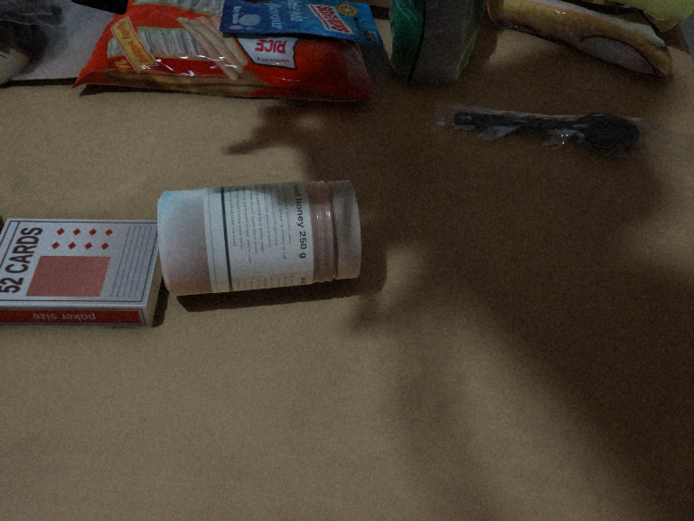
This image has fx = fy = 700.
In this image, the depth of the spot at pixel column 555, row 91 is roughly 21.9 inches.
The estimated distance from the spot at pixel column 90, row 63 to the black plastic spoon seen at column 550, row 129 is 13.3 inches.
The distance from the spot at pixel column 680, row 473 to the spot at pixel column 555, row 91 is 12.7 inches.
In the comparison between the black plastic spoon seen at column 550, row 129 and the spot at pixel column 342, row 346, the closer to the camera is the spot at pixel column 342, row 346.
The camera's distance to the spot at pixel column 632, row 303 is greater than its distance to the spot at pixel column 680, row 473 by 2.8 inches.
